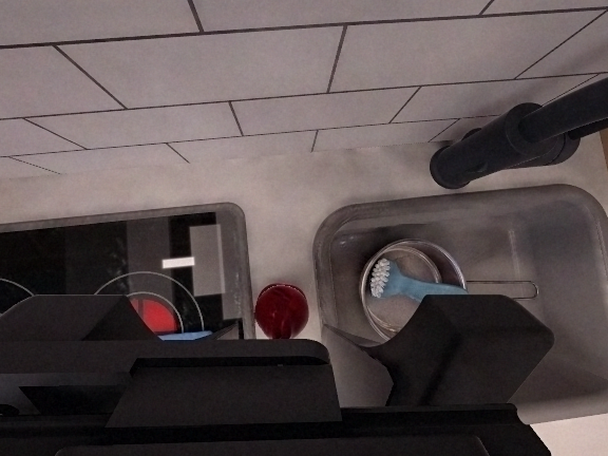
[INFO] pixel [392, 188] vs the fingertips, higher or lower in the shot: higher
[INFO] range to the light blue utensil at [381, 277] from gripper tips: 11.7cm
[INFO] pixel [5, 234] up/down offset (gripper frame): up: 4.2cm
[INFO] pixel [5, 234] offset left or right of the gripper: left: 20.5cm
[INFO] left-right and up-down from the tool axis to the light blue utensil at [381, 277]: right: 9.4cm, down: 1.5cm
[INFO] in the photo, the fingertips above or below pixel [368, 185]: below
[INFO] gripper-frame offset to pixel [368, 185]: right: 7.3cm, up: 7.0cm, forward: 8.1cm
